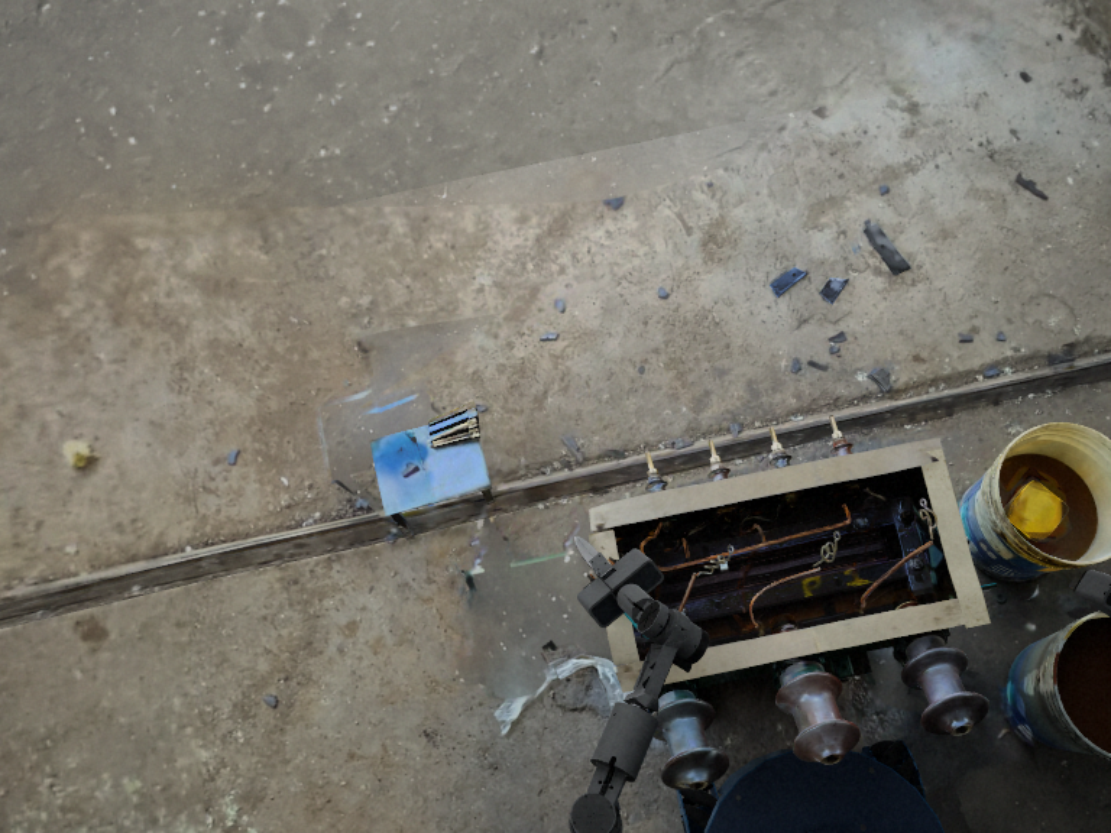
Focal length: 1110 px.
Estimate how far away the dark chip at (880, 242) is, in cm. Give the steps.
True size ≈ 15.3 cm
Edges: (867, 225), (902, 271)
Size in pixels = √((902 − 867)² + (271 − 225)²) = 58 px
Depth = focal length × true size / size in pixels = 1110 × 15.3 / 58 = 292.8 cm
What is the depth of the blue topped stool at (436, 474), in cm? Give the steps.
True size ≈ 25.6 cm
Edges: (380, 492), (485, 459)
Size in pixels = √((485 − 380)² + (492 − 459)²) = 110 px
Depth = focal length × true size / size in pixels = 1110 × 25.6 / 110 = 258.3 cm
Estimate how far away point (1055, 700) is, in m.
2.249
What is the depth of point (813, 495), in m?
2.208
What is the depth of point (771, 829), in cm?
227.4
